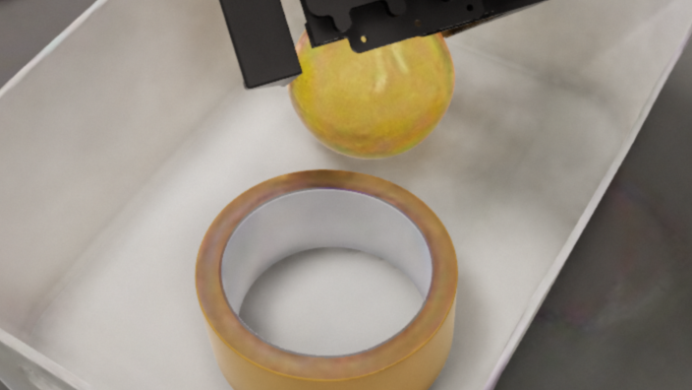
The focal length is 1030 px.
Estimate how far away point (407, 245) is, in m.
0.41
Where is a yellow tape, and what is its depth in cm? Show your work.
Location: (376, 219)
Edge pixels: (198, 299), (455, 299)
Apparent size = 455 - 198 = 257 px
Physical size: about 9.3 cm
Depth = focal length * physical size / apparent size = 1030 * 9.3 / 257 = 37.3 cm
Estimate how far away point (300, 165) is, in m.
0.47
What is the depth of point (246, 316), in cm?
41.5
